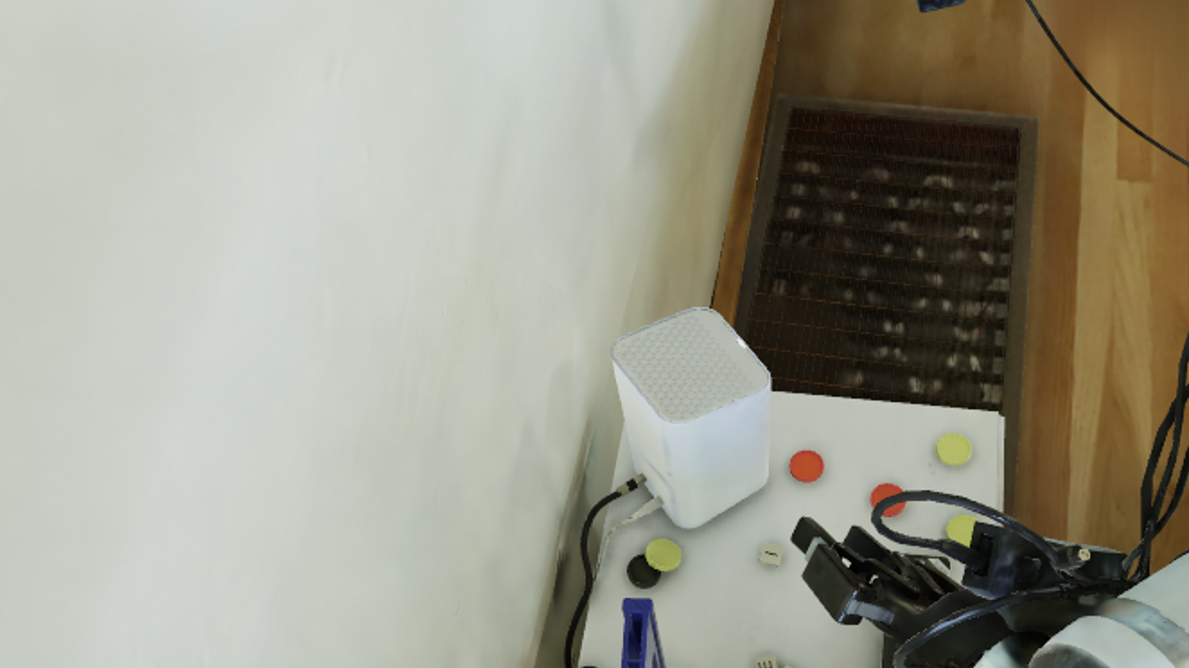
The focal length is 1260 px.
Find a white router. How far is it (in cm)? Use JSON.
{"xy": [686, 404], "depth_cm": 98.8}
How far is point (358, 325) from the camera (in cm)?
65.9
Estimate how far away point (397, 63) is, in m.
0.664
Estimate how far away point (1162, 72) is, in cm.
222.4
